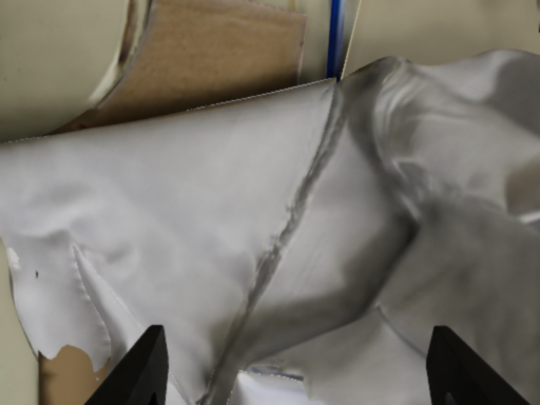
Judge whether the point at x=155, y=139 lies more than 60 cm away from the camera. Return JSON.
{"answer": false}
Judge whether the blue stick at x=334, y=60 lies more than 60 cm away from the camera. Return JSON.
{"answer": false}
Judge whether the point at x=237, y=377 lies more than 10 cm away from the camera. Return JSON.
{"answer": true}
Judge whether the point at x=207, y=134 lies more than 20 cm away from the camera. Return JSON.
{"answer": true}
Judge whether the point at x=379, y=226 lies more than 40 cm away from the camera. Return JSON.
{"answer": false}
